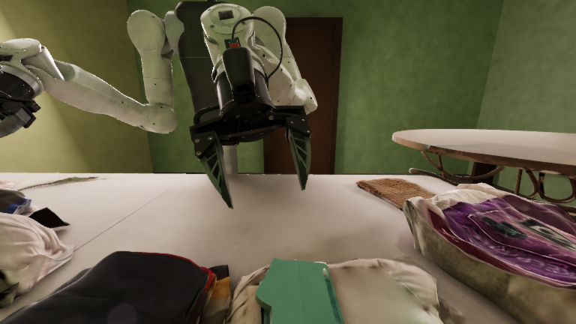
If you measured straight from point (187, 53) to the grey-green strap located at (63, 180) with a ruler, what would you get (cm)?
about 58.1 centimetres
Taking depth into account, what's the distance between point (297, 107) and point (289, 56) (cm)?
about 45.3 centimetres
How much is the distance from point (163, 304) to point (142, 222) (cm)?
about 30.9 centimetres
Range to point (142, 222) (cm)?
about 44.6 centimetres
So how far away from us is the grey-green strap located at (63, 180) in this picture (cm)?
about 68.9 centimetres
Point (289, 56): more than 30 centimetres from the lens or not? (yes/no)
yes
